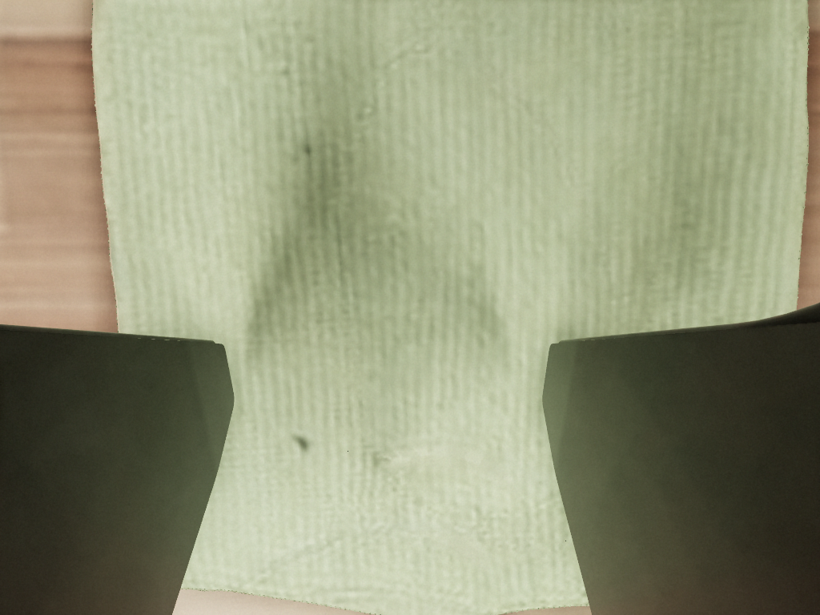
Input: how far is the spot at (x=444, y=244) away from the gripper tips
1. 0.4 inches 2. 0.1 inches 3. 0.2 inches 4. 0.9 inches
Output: 4
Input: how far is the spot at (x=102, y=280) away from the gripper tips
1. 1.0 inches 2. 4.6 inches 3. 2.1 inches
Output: 3
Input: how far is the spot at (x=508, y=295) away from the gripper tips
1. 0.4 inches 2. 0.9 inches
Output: 2
